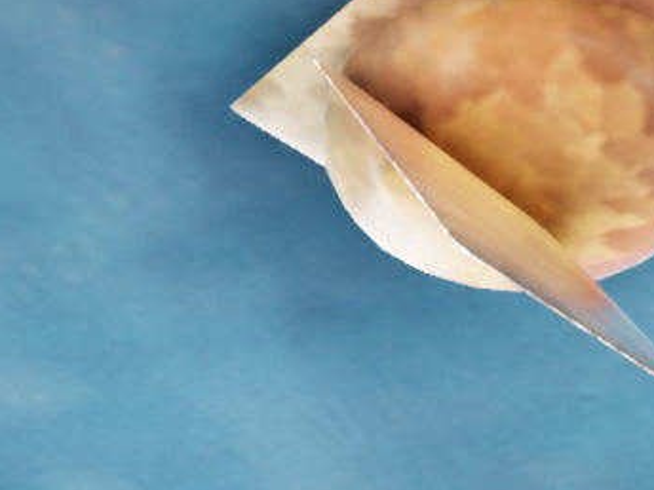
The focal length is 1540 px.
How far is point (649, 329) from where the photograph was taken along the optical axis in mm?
148

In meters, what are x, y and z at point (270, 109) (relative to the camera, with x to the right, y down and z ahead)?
(-0.004, -0.010, 0.114)

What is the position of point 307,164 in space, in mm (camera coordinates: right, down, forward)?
(-2, -7, 127)

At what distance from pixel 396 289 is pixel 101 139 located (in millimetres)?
33

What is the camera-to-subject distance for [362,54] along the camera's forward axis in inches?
4.12

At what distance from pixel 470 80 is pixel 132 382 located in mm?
65

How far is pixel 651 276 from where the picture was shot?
141 millimetres

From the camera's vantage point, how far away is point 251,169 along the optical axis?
5.03 inches

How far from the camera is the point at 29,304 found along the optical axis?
142 millimetres

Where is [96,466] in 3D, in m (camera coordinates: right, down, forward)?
(-0.025, 0.024, 0.167)

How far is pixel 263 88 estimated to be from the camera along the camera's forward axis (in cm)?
11.2

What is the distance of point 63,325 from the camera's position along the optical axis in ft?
0.48

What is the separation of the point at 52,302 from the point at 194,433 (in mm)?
27

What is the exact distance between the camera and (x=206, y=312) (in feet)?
0.47

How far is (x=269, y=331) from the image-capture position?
14.7 cm
